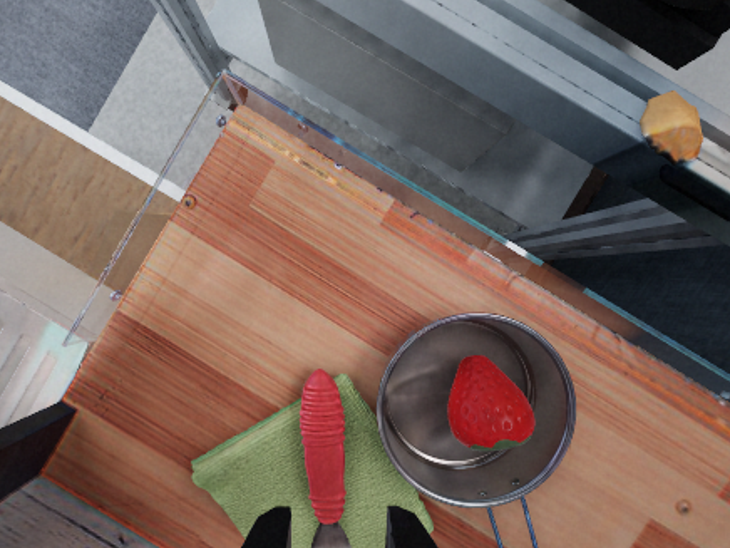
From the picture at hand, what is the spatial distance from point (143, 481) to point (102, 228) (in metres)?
0.226

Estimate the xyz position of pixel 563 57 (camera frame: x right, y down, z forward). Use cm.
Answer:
(11.2, -12.6, 21.9)

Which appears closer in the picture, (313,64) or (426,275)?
(426,275)

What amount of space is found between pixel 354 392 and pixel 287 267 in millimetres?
80

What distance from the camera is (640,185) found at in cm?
25.8

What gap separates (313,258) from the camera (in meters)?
0.190

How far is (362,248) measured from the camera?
0.193m

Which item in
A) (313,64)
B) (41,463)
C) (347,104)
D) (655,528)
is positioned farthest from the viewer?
(347,104)

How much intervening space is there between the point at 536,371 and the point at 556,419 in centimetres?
2.5

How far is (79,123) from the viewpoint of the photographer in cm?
68.6

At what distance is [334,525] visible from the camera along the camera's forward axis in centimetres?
17.9

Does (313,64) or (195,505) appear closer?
(195,505)

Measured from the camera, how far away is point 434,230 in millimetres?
198

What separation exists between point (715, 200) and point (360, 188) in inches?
8.52

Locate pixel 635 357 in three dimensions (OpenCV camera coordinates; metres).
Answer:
(0.150, 0.049, 0.209)

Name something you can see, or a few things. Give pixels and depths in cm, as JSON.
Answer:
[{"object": "red strawberry", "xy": [479, 414], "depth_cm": 16.0}, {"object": "fork", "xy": [320, 454], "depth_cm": 16.7}, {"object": "silver metal pan", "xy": [464, 480], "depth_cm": 18.5}]

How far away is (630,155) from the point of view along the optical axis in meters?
0.237

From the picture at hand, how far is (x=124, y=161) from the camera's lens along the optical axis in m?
0.290
